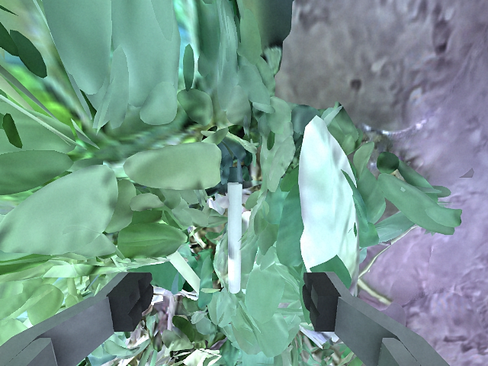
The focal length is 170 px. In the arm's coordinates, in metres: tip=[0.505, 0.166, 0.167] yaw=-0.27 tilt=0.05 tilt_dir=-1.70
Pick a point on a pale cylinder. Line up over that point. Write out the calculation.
Pale cylinder: at (232, 217)
Going straight down, the gripper lands at: (235, 214)
Error right in the image ≈ -0.003 m
Error up in the image ≈ -0.003 m
Image right, in the arm's axes = (cos(yaw), sin(yaw)) = (cos(-0.27), sin(-0.27)) = (0.964, -0.267)
Image up, in the arm's axes = (-sin(yaw), cos(yaw)) = (0.267, 0.964)
Move = error right × image right + error up × image up = -0.003 × (0.964, -0.267) + (-0.003) × (0.267, 0.964) = (-0.004, -0.002) m
Goal = tip + move = (0.505, 0.166) + (-0.004, -0.002) = (0.501, 0.164) m
Distance to move = √((-0.004)² + (-0.002)²) = 0.004 m
Lined up to begin with (within 0.02 m)? 0.004 < 0.02, so yes
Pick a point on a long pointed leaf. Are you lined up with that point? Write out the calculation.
Long pointed leaf: at (319, 207)
Going straight down, the gripper lands at: (235, 214)
Error right in the image ≈ 0.080 m
Error up in the image ≈ 0.013 m
Image right, in the arm's axes = (cos(yaw), sin(yaw)) = (cos(-0.27), sin(-0.27)) = (0.964, -0.267)
Image up, in the arm's axes = (-sin(yaw), cos(yaw)) = (0.267, 0.964)
Move = error right × image right + error up × image up = 0.080 × (0.964, -0.267) + 0.013 × (0.267, 0.964) = (0.081, -0.009) m
Goal = tip + move = (0.505, 0.166) + (0.081, -0.009) = (0.586, 0.157) m
Distance to move = √(0.081² + (-0.009)²) = 0.081 m
Lined up (within 0.02 m)? 0.081 ≥ 0.02, so no
